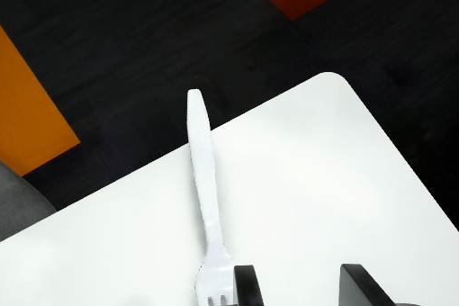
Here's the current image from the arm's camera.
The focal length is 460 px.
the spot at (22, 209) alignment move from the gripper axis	left by 24.2 cm, down by 7.0 cm
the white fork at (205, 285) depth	22.7 cm
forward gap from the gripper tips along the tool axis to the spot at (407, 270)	6.3 cm
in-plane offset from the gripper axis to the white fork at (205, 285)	left by 3.2 cm, down by 2.5 cm
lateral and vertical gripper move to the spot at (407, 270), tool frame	right by 6.9 cm, down by 2.0 cm
